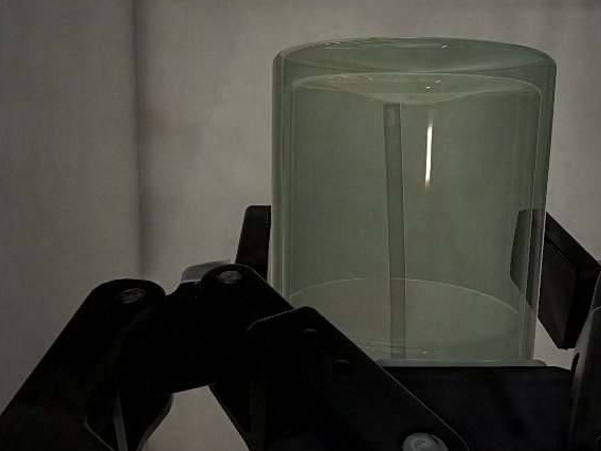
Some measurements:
(1) Would point column 556, row 260 be farther from the viewpoint than point column 440, row 399? Return JSON.
Solution: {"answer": true}
(2) What is the range offset of point column 596, row 18 behind point column 506, row 421, in centimetres? Return JSON.
Solution: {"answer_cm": 17.9}
(3) Range to point column 105, row 350, in centimetres? Return JSON.
Solution: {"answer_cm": 9.8}
(4) In the actual world, point column 440, row 399 is how far from point column 556, row 260, in centimetres? Return JSON.
Solution: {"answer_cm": 6.5}
(5) Distance of point column 528, row 410 from the lens, in centimetres? Return JSON.
Solution: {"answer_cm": 8.7}
(6) Are the camera and point column 546, row 295 separated by more than 6.4 cm? Return JSON.
Solution: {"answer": true}
